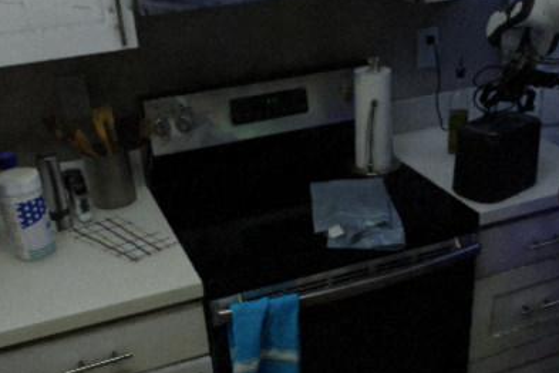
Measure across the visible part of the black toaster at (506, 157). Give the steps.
True size ≈ 23.8 cm
Opposite edges: (455, 153), (538, 160)
Size in the image = sqrt((538 - 455)^2 + (160 - 153)^2) = 83 px
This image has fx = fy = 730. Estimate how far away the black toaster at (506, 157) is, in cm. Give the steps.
Depth = focal length * true size / size in the image = 730 * 23.8 / 83 = 209.3 cm
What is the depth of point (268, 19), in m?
2.146
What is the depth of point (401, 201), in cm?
201.2
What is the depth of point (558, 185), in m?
2.044
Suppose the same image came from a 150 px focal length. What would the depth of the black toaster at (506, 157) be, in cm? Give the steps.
Depth = focal length * true size / size in the image = 150 * 23.8 / 83 = 43.0 cm
